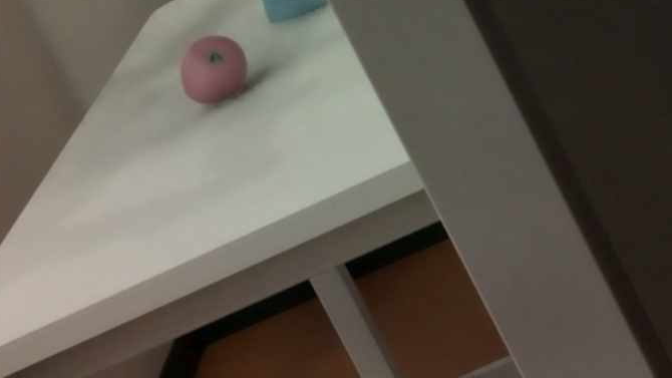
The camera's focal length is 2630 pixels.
**Question:** i need the depth for the pink peach located at 211,58
Tell me briefly.
**Answer:** From the viewpoint of this photo, the pink peach located at 211,58 is 2.52 m away.

**Question:** How far should the jaws open to grab the pink peach located at 211,58? Tell me briefly.
**Answer:** The pink peach located at 211,58 measures 0.06 m across.

